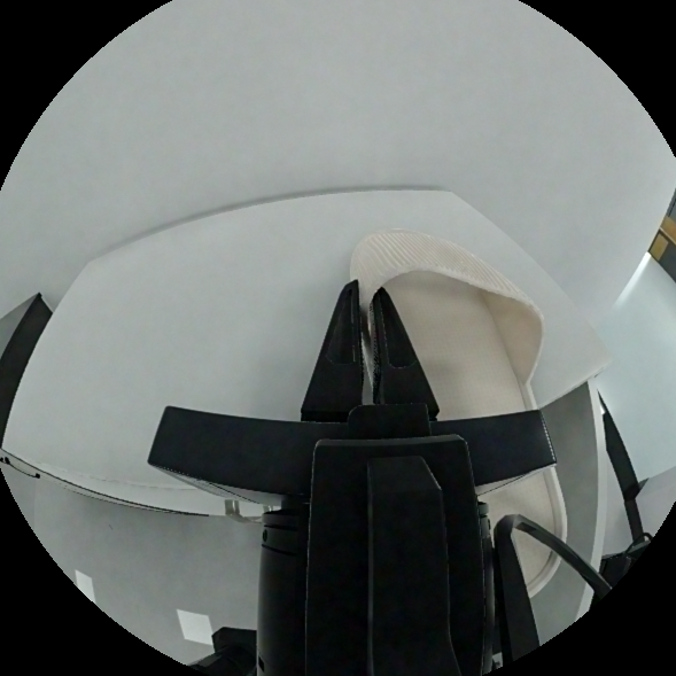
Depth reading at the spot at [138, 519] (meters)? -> 0.688
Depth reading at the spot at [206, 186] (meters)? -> 0.256
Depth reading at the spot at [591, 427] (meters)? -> 0.111
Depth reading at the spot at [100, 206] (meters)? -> 0.216
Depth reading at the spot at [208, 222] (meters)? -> 0.277
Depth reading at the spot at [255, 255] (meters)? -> 0.214
